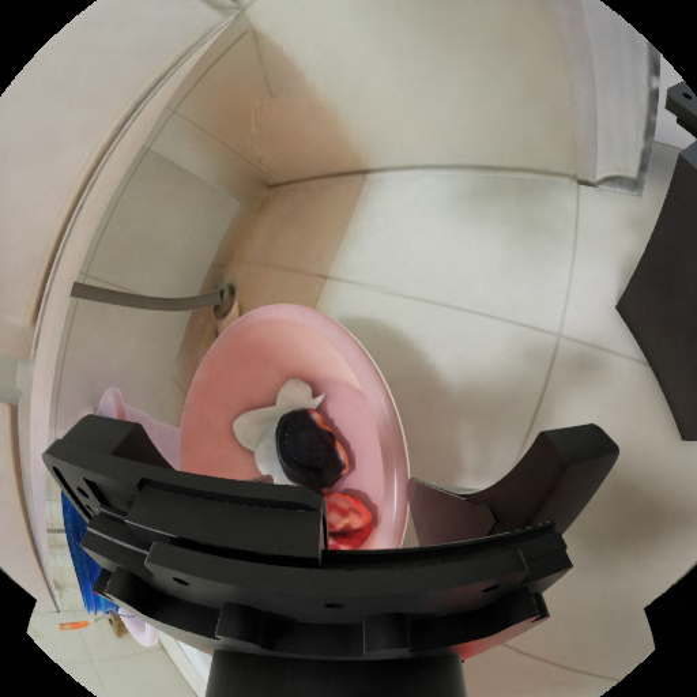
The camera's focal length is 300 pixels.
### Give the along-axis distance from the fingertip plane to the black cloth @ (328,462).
It's 4 inches.

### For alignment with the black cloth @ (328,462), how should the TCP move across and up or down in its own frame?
Move 1 inch to the left and 4 inches down.

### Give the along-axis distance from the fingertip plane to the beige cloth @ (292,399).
It's 7 inches.

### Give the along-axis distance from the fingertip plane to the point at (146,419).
It's 9 inches.

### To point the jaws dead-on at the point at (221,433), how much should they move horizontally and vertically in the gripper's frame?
The alignment correction needed for the point at (221,433) in the tool frame is 6 inches left and 5 inches down.

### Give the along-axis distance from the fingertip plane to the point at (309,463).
It's 4 inches.

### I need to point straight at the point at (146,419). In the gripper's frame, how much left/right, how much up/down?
The in-plane displacement from the gripper axis to the point at (146,419) amounts to 14 inches left and 6 inches down.

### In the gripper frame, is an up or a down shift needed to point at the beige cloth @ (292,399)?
In the gripper's own frame, pointing straight at the beige cloth @ (292,399) requires the gripper to move down.

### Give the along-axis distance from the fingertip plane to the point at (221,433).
It's 7 inches.

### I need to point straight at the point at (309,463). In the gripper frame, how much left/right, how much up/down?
The alignment correction needed for the point at (309,463) in the tool frame is 1 inch left and 4 inches down.

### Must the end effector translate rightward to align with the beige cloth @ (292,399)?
No

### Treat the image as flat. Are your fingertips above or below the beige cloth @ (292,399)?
In the image, the fingertips are below the beige cloth @ (292,399).

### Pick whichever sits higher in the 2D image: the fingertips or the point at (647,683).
The fingertips are higher in the 2D image.

